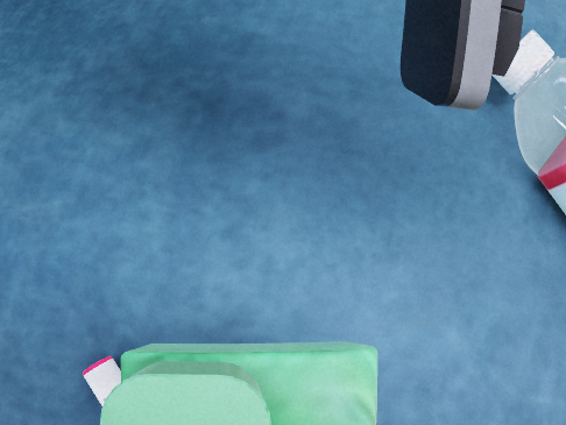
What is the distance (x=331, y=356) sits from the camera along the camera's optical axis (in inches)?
3.67

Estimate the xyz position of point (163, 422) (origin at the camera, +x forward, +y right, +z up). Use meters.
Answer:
(0.066, -0.019, -0.034)

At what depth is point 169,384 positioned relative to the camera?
67 millimetres

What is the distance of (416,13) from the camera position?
0.235ft

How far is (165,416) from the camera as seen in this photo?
66 mm

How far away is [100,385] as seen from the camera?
0.174 meters

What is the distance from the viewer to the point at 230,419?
0.067m

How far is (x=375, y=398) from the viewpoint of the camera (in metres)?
0.098

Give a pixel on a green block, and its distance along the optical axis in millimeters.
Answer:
(184,415), 66 millimeters

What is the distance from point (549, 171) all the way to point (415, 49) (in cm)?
19.7

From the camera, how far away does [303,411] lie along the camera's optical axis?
0.090m

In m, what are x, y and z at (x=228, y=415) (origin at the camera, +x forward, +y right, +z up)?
(0.067, -0.008, -0.033)
